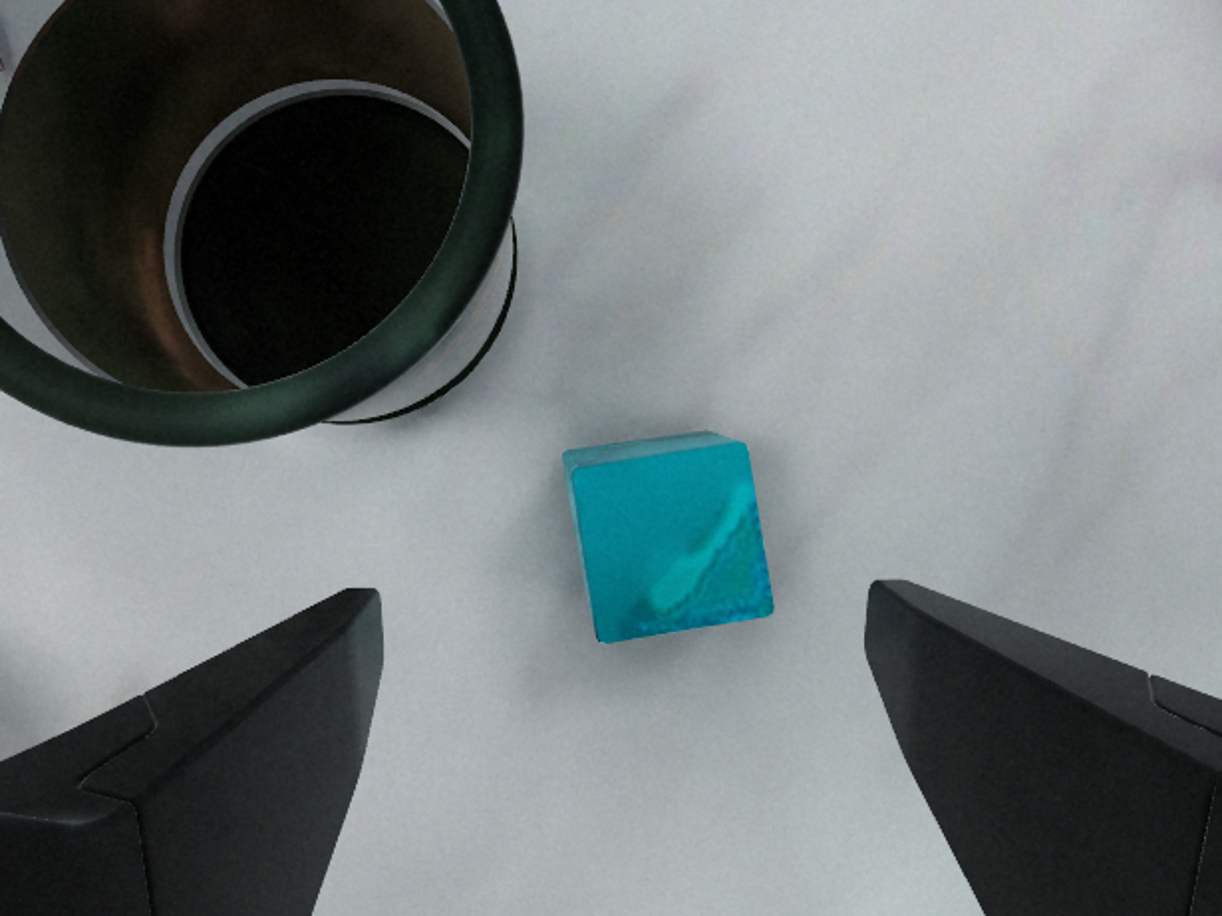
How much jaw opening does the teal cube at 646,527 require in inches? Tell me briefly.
Something like 1.5 inches.
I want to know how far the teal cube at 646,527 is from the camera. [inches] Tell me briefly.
Around 7.1 inches.
